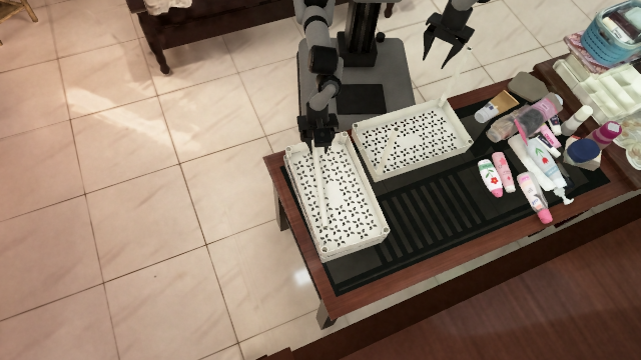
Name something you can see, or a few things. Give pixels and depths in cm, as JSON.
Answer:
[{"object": "pale pink bottle", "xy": [509, 183], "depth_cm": 122.8}, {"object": "white pole", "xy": [315, 156], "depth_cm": 118.2}, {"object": "white gold tube", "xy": [496, 109], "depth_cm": 134.5}, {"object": "white perforated tray", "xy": [366, 154], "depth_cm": 121.6}]

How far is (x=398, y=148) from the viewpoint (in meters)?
1.271

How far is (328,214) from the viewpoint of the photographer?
3.678ft

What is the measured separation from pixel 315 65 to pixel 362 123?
36.8 centimetres

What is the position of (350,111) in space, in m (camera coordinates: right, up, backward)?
(0.117, 0.271, -1.635)

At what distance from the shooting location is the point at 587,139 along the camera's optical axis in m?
1.248

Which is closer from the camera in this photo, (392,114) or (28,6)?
(392,114)

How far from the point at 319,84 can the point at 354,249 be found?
0.435 meters

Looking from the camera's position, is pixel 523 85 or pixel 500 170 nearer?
pixel 500 170

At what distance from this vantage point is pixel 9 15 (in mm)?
1907

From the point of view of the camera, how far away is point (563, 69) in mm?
1397

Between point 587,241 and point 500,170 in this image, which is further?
point 587,241

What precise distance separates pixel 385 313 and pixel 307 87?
93.8cm

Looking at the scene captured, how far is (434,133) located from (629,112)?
0.646 m

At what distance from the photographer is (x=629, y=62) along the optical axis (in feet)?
4.178

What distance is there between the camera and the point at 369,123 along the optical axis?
1284 millimetres

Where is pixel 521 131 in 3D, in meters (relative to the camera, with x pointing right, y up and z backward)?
(0.598, 0.145, -1.234)

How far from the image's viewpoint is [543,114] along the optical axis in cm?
127.8
